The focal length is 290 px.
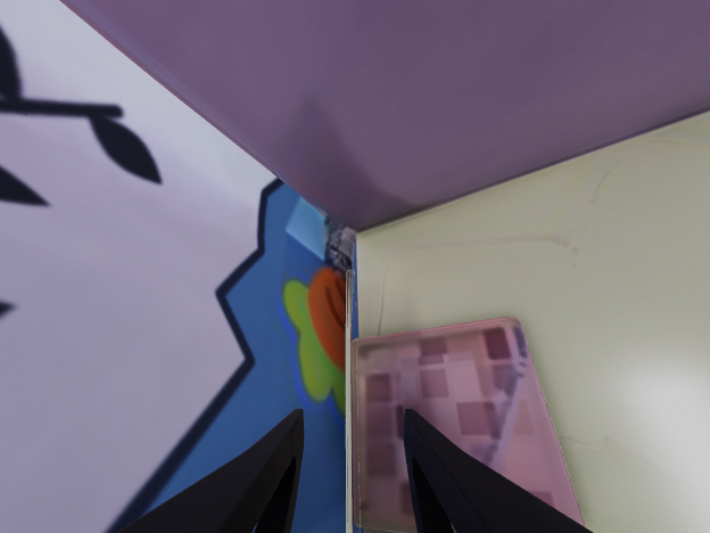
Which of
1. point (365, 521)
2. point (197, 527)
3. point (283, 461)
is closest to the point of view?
point (197, 527)

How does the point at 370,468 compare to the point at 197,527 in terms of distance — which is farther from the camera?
the point at 370,468

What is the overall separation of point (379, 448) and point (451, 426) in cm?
4.6

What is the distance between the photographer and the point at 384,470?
0.167m

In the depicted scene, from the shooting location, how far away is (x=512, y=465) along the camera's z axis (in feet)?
0.462

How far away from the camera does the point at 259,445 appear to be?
7.1 cm

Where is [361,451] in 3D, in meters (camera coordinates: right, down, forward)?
(0.004, 0.117, 0.177)

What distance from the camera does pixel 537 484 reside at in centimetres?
13.4

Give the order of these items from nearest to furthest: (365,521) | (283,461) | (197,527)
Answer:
(197,527) < (283,461) < (365,521)

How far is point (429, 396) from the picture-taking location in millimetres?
173

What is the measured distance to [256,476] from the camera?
57 millimetres

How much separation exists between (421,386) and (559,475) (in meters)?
0.073

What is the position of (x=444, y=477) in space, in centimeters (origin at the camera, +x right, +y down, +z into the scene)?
(1.9, 4.6, 6.1)

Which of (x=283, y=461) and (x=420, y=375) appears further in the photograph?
(x=420, y=375)

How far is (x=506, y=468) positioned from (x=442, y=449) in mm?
107

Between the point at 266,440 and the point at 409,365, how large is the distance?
5.08 inches

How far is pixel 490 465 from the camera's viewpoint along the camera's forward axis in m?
0.145

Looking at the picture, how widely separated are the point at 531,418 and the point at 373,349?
0.098 meters

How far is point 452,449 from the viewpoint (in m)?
0.069

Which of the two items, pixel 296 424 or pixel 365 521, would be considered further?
pixel 365 521

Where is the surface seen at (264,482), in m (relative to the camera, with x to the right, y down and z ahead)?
(-0.019, 0.047, 0.061)

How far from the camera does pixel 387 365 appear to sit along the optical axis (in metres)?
0.195

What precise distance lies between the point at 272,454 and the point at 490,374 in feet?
0.451
